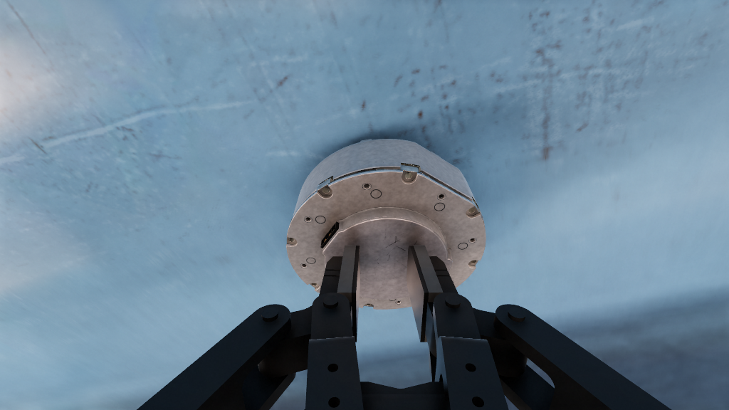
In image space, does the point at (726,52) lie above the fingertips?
yes
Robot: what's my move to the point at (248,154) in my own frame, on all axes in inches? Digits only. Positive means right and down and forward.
(-3, -2, +2)
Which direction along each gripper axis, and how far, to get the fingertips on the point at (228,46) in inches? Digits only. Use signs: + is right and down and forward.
(-3, -4, +1)
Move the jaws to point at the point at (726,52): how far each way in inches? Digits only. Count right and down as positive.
(+6, -4)
